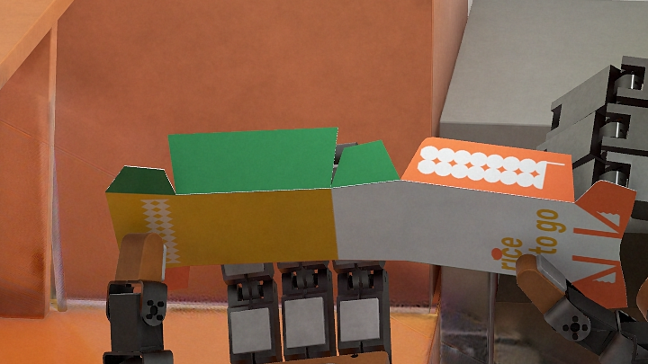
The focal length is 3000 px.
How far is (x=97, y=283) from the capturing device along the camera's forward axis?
2.71 metres

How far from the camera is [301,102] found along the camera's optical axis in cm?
263.9

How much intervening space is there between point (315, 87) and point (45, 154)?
0.24 m

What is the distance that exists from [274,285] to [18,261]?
679mm

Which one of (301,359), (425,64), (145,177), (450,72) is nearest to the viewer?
(145,177)

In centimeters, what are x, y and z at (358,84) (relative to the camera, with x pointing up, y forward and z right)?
(8.6, 262.9, 3.0)

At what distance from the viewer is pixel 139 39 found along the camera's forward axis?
2.64 m

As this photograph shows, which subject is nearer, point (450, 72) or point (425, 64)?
point (425, 64)

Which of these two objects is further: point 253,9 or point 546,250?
point 253,9

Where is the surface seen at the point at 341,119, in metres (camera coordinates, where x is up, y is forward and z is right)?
(0.055, 2.640, 0.015)

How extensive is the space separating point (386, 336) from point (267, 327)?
0.08 m

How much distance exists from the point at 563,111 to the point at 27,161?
0.82 m

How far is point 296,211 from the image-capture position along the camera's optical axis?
1.88 m

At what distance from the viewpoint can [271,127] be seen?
2.65 m

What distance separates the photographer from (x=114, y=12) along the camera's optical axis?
263.4 centimetres

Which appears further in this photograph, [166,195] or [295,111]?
[295,111]

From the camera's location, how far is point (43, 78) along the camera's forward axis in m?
2.60

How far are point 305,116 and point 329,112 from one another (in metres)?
0.02

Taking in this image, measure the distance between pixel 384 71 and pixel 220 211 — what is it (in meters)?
0.76

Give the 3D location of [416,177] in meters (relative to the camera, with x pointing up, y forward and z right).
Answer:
(0.003, 1.851, 0.057)

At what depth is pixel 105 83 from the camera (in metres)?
2.65

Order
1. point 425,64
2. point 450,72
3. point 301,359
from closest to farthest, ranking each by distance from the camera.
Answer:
1. point 301,359
2. point 425,64
3. point 450,72

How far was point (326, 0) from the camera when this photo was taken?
102.76 inches
